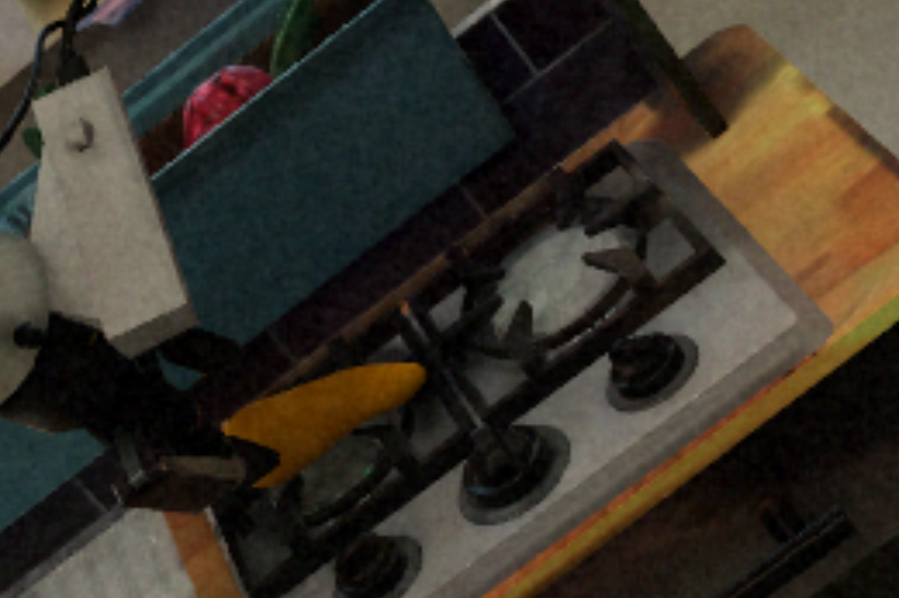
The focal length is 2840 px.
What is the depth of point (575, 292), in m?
1.386
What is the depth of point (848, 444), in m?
1.311
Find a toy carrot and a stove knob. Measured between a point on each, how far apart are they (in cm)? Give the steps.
Toy carrot: pixel (306, 416), depth ≈ 139.0 cm
Stove knob: pixel (637, 371), depth ≈ 130.2 cm
Offset across the image ≈ 14.6 cm
Depth offset = 139.0 - 130.2 = 8.8 cm
Distance = √(offset across the image² + depth offset²) = √(14.6² + 8.8²) = 17.0 cm
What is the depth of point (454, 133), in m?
1.462
